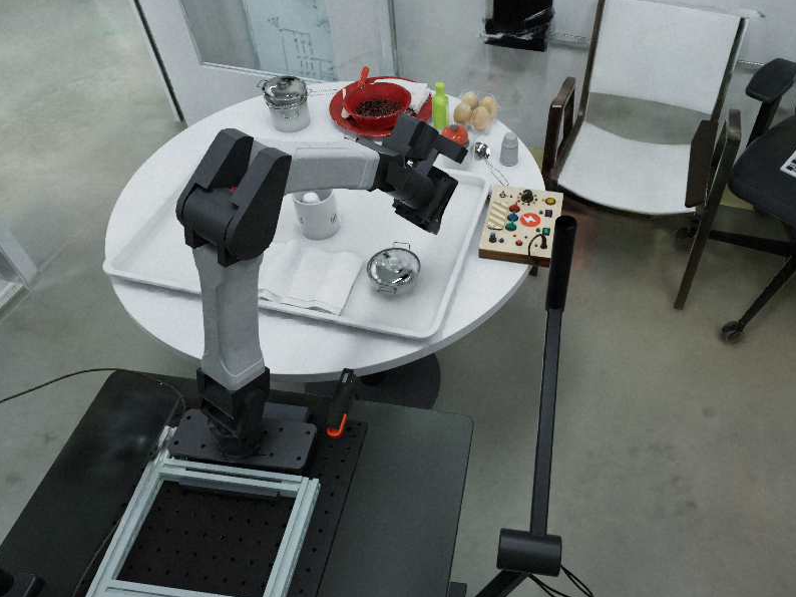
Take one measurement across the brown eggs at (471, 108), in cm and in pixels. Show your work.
Physical size ~ 10.6 cm
Endpoints: (454, 102), (496, 117)
Apparent size = sqrt((496 - 454)**2 + (117 - 102)**2) = 45 px
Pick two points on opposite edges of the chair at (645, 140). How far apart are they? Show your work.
Physical size ~ 53.8 cm
Endpoints: (550, 107), (730, 169)
Apparent size = sqrt((730 - 550)**2 + (169 - 107)**2) = 190 px
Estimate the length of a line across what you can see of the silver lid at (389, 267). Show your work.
Physical size ~ 9.1 cm
Endpoints: (368, 267), (418, 267)
Apparent size = 418 - 368 = 50 px
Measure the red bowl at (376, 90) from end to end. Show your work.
Physical size ~ 15.6 cm
Endpoints: (342, 105), (408, 105)
Apparent size = 408 - 342 = 66 px
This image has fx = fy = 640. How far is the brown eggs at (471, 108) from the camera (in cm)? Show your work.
Depth = focal length * physical size / apparent size = 640 * 10.6 / 45 = 150.8 cm
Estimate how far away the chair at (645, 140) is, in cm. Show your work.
Depth = focal length * physical size / apparent size = 640 * 53.8 / 190 = 181.2 cm
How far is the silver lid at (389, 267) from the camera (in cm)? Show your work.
Depth = focal length * physical size / apparent size = 640 * 9.1 / 50 = 116.5 cm
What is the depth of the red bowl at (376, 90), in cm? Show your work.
Depth = focal length * physical size / apparent size = 640 * 15.6 / 66 = 151.3 cm
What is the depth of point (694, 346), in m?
2.022
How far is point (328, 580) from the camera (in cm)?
83.5
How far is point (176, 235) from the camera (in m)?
1.271
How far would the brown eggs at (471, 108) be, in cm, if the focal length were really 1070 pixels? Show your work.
Depth = focal length * physical size / apparent size = 1070 * 10.6 / 45 = 252.0 cm
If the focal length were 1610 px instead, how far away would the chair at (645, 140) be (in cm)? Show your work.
Depth = focal length * physical size / apparent size = 1610 * 53.8 / 190 = 455.9 cm
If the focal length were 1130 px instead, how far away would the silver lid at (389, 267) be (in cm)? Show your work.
Depth = focal length * physical size / apparent size = 1130 * 9.1 / 50 = 205.7 cm
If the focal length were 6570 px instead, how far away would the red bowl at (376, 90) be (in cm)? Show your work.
Depth = focal length * physical size / apparent size = 6570 * 15.6 / 66 = 1552.9 cm
